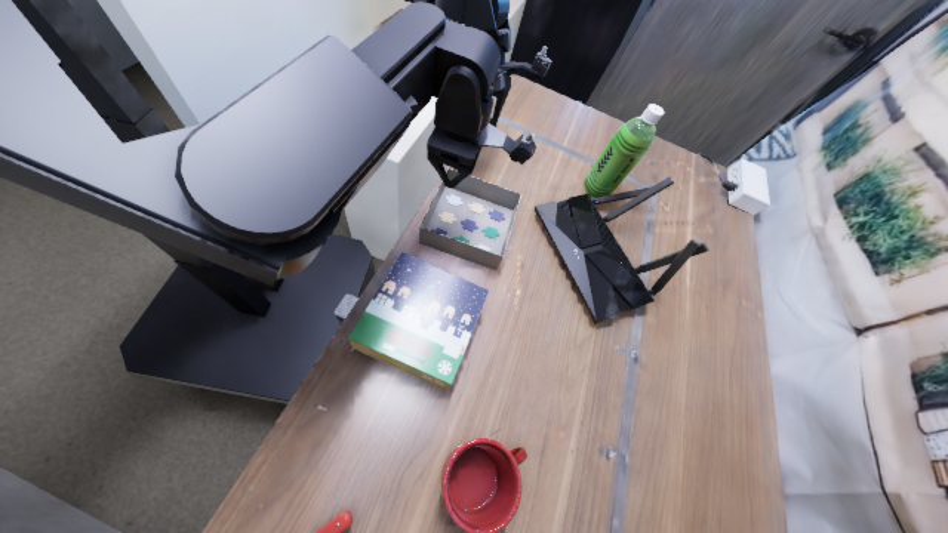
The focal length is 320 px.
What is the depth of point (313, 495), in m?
0.393
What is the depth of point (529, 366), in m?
0.520
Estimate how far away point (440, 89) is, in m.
0.362
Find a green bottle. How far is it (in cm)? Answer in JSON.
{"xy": [616, 162], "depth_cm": 63.9}
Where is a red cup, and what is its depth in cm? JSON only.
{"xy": [482, 495], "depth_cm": 42.1}
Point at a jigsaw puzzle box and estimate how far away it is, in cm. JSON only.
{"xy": [443, 310], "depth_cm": 48.1}
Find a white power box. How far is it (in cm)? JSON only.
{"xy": [753, 196], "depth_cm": 77.5}
